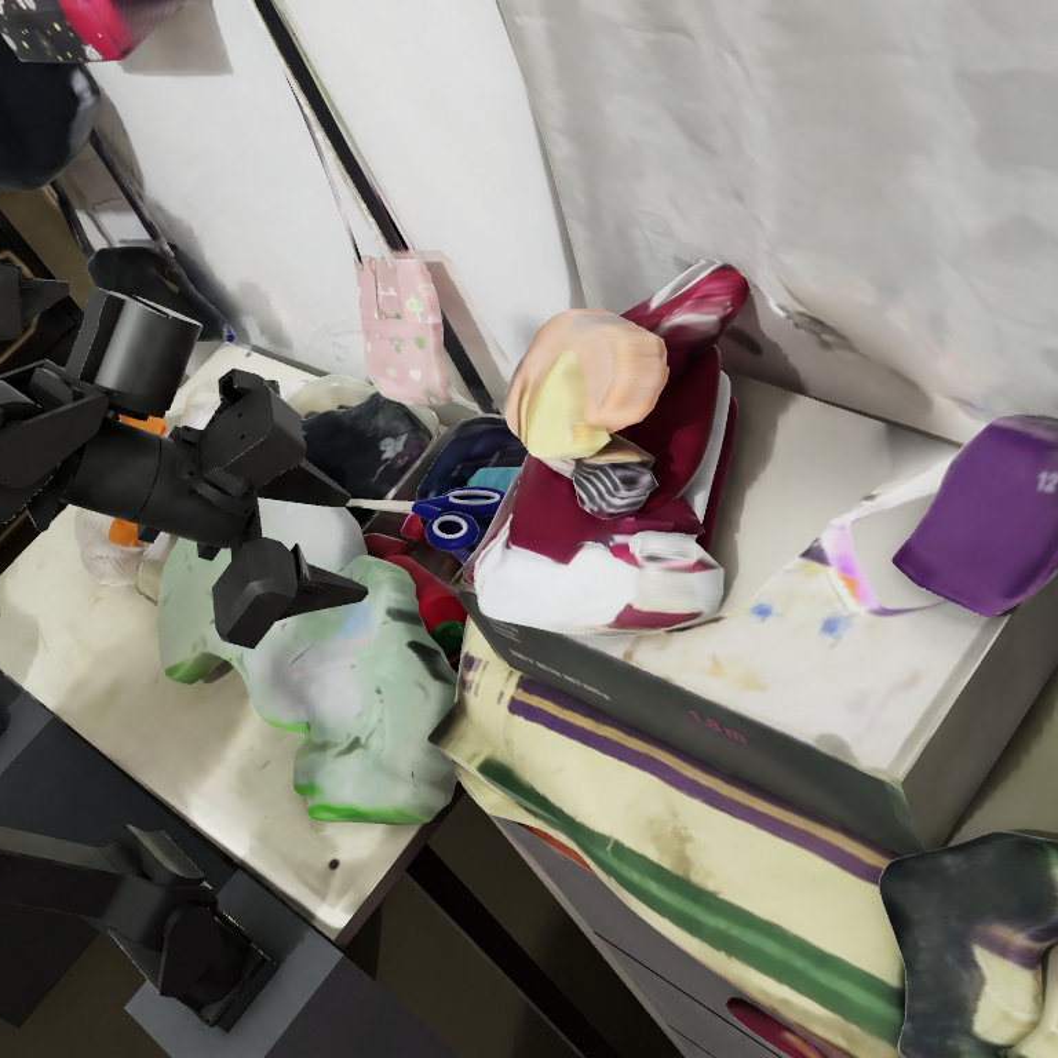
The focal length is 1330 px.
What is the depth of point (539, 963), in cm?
177.0
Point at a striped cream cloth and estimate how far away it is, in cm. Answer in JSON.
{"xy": [798, 896], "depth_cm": 81.1}
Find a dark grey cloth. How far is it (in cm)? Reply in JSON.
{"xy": [976, 956], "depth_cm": 73.1}
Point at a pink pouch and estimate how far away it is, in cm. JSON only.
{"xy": [416, 324], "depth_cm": 117.3}
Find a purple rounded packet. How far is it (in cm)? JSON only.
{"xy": [1036, 507], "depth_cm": 75.6}
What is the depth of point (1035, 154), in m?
0.654
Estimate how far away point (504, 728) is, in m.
0.990
